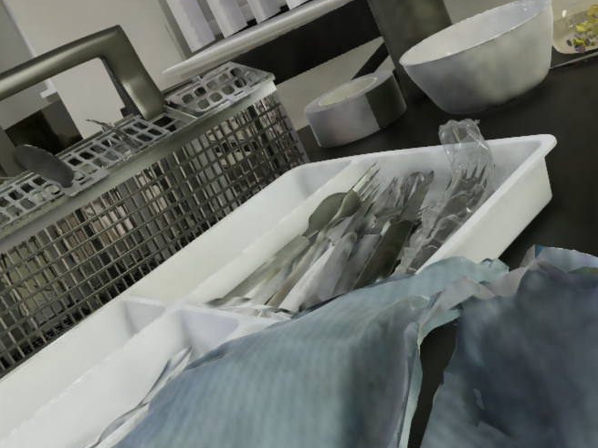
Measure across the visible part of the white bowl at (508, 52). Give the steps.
Real span: about 13.6 cm
Opposite edges: (420, 87), (552, 35)
Span in pixels = sqrt((552 - 420)^2 + (87 - 35)^2) = 142 px
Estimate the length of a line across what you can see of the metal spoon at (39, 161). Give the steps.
Real span: about 5.7 cm
Opposite edges: (15, 149), (73, 178)
Span in pixels = sqrt((73 - 15)^2 + (178 - 149)^2) = 65 px
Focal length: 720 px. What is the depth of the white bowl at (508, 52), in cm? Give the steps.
Distance from the camera = focal length * real span / span in pixels = 720 * 13.6 / 142 = 69.0 cm
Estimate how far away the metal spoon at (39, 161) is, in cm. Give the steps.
Distance from the camera = focal length * real span / span in pixels = 720 * 5.7 / 65 = 63.1 cm
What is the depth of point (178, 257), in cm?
61.7
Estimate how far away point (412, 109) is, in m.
0.89
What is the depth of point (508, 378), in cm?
26.6
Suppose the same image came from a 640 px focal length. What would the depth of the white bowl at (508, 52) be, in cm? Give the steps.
Distance from the camera = focal length * real span / span in pixels = 640 * 13.6 / 142 = 61.3 cm
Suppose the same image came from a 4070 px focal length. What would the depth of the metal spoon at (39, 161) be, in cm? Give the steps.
Distance from the camera = focal length * real span / span in pixels = 4070 * 5.7 / 65 = 356.9 cm
